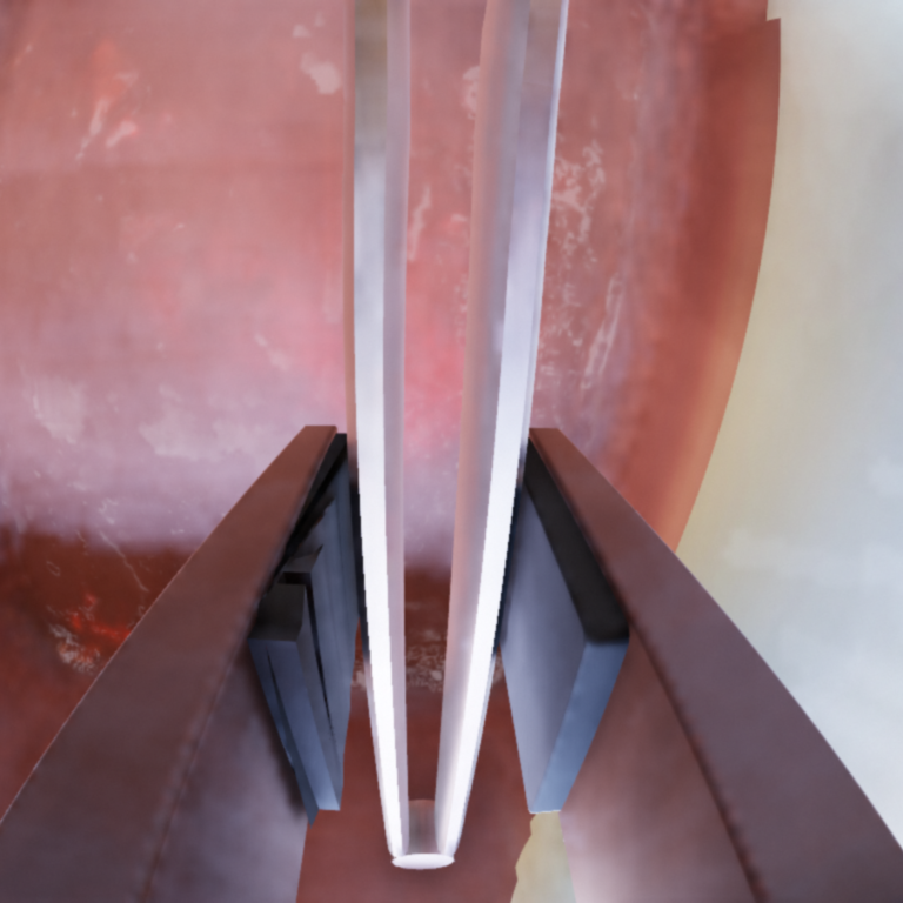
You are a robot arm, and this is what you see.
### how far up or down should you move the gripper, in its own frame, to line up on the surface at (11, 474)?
1.8 cm down

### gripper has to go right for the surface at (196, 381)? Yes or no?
No

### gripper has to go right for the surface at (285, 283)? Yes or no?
No

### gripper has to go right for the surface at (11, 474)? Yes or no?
No

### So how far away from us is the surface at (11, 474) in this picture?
About 11.9 cm

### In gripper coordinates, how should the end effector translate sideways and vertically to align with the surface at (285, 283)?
3.7 cm left, 2.9 cm up

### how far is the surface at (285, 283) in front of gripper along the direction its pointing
About 6.9 cm

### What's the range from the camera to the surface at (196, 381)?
About 12.2 cm

